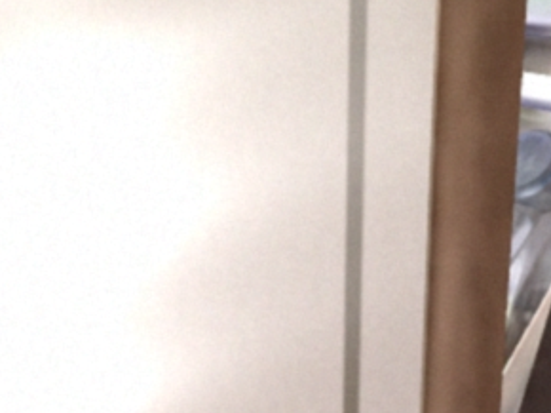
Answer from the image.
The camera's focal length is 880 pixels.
Which sits further from the lens, the surface at <422, 113> or the surface at <287, 23>? Use a full sentence.
Of the surface at <287, 23> and the surface at <422, 113>, the camera is farther from the surface at <287, 23>.
I want the depth gap: how far behind the surface at <99, 158> is the surface at <42, 174> in inches? Use a full sentence.
Along the optical axis, the surface at <42, 174> is offset behind the surface at <99, 158> by 2.1 in.
Please tell me the depth of the surface at <306, 86> as seen from the camera. (Unit: inches) Use a full sentence.
From the lens, the surface at <306, 86> is about 6.5 in away.
depth of the surface at <329, 303>
(Unit: inches) Use a full sentence.
As far as I can tell, the surface at <329, 303> is 6.6 in from the camera.
Estimate the camera's range to the surface at <342, 396>. (Unit: inches) Use a full sentence.
The image puts the surface at <342, 396> at a depth of 6.6 in.
